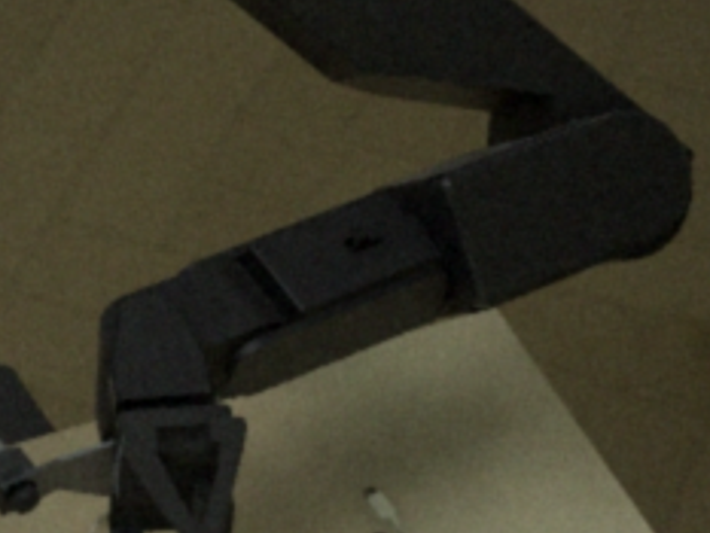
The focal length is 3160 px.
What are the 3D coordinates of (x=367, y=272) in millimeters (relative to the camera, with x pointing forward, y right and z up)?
(1866, 7, -4)

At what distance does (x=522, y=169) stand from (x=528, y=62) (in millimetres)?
72

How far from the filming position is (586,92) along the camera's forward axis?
6.338 feet

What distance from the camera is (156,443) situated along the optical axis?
5.591ft

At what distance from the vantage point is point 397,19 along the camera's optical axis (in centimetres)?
187.9

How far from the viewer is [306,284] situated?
1.854 metres

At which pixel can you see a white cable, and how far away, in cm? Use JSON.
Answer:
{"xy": [385, 516], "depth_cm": 196.0}

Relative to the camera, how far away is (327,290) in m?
1.852

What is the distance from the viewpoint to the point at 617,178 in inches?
75.33

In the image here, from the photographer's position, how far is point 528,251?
1.883 m

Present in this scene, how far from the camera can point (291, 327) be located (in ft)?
6.034

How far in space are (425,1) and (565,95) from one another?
0.108 m

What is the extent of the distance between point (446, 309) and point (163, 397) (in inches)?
8.62

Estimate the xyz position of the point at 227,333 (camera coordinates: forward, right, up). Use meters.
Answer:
(1.821, -0.074, -0.039)

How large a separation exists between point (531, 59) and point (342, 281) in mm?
185
